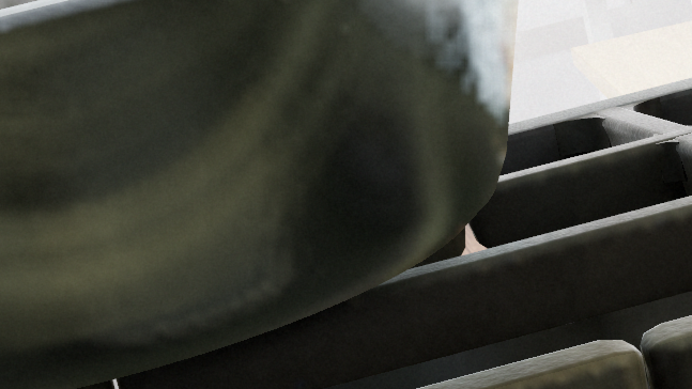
<question>Looking at this photo, is the pan at <223, 224> or the surface at <605, 298> farther from where the picture was taken?</question>
<answer>surface at <605, 298></answer>
<question>Find the distance between the surface at <552, 374> and the camera. (in millimeters) Digits only.</question>
<answer>134</answer>
<question>Depth of the surface at <301, 218> from the viewer in millimeters? Digits only.</question>
<answer>161</answer>
<question>The surface at <332, 317> or the surface at <3, 205>, which one's closer?</question>
<answer>surface at <3, 205></answer>
<question>What is the distance between the camera and the surface at <17, 280> in millimeters? Digits only.</question>
<answer>152</answer>
